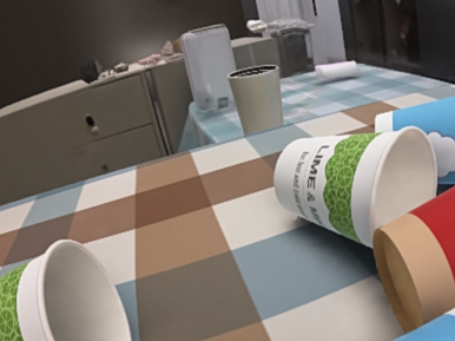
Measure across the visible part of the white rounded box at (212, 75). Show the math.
Actual size ~ 20.2 cm
Opposite edges: (202, 28), (220, 108)
Size in the image = sqrt((220 - 202)**2 + (108 - 28)**2) = 82 px
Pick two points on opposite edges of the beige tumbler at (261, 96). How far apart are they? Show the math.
Actual size ~ 7.0 cm
Opposite edges: (235, 104), (280, 92)
Size in the image = sqrt((280 - 235)**2 + (104 - 92)**2) = 47 px
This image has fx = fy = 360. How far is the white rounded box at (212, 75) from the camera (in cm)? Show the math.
Depth = focal length * actual size / size in the image = 360 * 20.2 / 82 = 88.7 cm
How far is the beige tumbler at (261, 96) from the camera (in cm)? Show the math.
Depth = focal length * actual size / size in the image = 360 * 7.0 / 47 = 53.6 cm
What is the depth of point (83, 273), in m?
0.162
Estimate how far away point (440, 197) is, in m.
0.136
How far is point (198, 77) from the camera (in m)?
0.840
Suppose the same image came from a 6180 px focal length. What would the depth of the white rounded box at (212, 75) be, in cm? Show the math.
Depth = focal length * actual size / size in the image = 6180 * 20.2 / 82 = 1522.4 cm
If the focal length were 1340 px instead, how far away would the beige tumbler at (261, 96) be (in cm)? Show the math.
Depth = focal length * actual size / size in the image = 1340 * 7.0 / 47 = 199.6 cm
